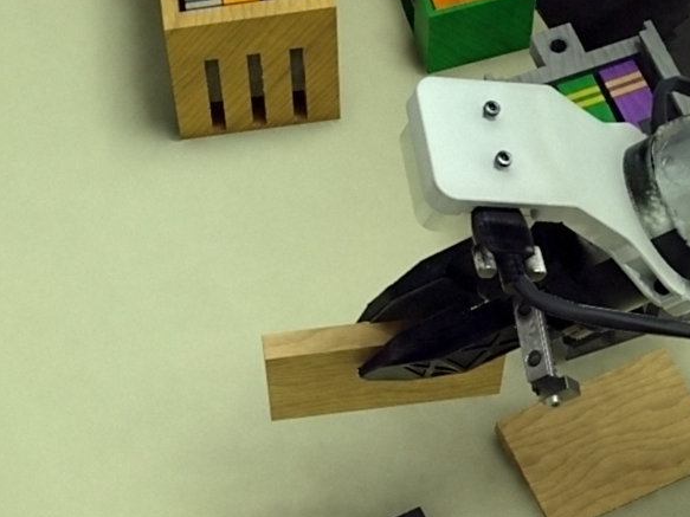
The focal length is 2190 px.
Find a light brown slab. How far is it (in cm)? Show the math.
Position in the image: (617, 430)
Edge pixels: (583, 383), (636, 500)
Size in the image = √((636 - 583)² + (500 - 383)²) = 128 px
Actual size ≈ 5.4 cm
Depth = focal length × actual size / size in the image = 2190 × 5.4 / 128 = 92.4 cm
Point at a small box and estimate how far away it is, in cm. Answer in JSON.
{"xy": [489, 18], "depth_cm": 99.9}
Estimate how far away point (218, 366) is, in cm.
97.1
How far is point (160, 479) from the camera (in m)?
0.95
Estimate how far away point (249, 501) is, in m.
0.94
